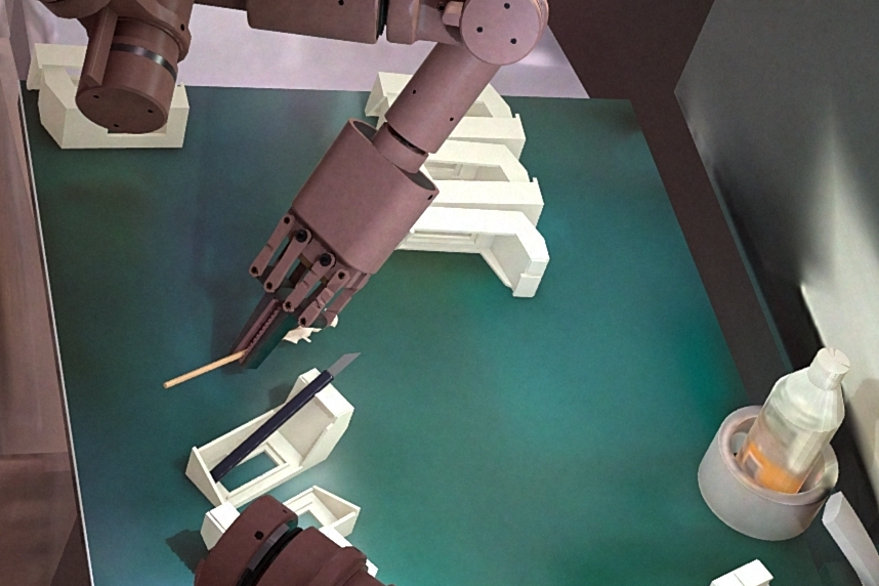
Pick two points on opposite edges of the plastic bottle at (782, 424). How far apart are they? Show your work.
Physical size ≈ 5.7 cm
Edge pixels: (760, 411), (824, 449)
Apparent size = √((824 - 760)² + (449 - 411)²) = 74 px
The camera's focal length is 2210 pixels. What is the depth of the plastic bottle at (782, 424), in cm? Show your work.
Distance = focal length · physical size / apparent size = 2210 · 5.7 / 74 = 170.2 cm
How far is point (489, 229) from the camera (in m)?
1.84
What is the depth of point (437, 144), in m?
1.63
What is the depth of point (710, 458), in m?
1.75
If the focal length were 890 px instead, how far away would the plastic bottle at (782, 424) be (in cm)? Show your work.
Distance = focal length · physical size / apparent size = 890 · 5.7 / 74 = 68.6 cm
